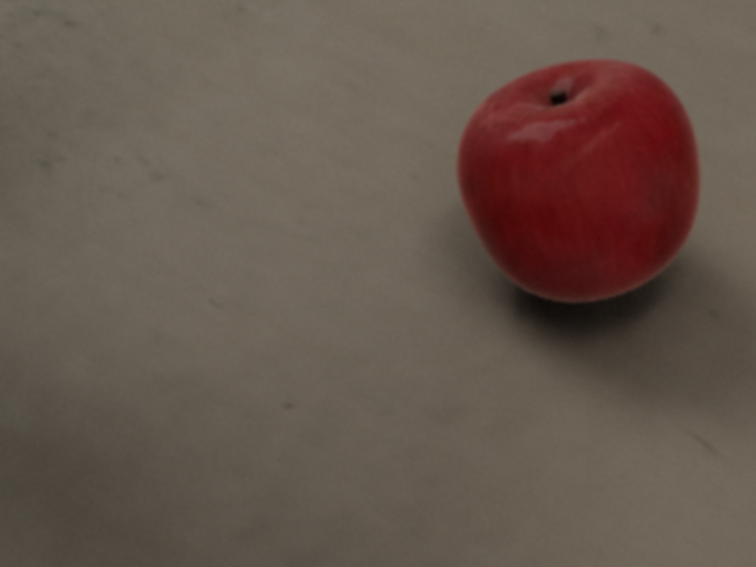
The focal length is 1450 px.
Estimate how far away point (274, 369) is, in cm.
45.7
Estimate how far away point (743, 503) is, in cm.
44.3
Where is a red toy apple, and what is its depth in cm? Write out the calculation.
Pixel: (579, 207)
Endpoints: (464, 210), (698, 151)
Size in the image = sqrt((698 - 464)**2 + (210 - 151)**2) = 241 px
Actual size ~ 7.6 cm
Depth = focal length * actual size / size in the image = 1450 * 7.6 / 241 = 45.7 cm
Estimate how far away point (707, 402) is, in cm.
47.0
